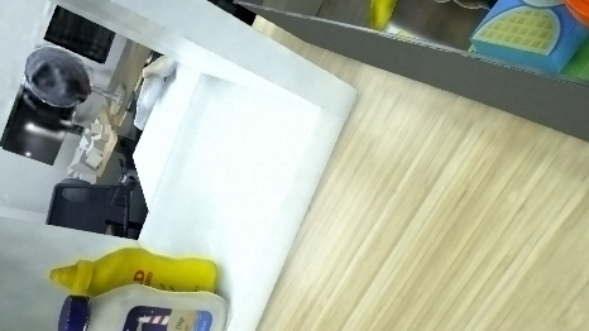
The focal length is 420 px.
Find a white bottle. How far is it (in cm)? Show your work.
Location: (171, 327)
Endpoints: (85, 320), (227, 320)
Span in pixels = 227 - 85 = 142 px
Physical span ≈ 14.8 cm
Distance from the camera = focal length * physical span / span in pixels = 420 * 14.8 / 142 = 43.8 cm
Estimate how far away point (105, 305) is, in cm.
40.8
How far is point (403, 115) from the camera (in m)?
0.416
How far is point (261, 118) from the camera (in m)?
0.550
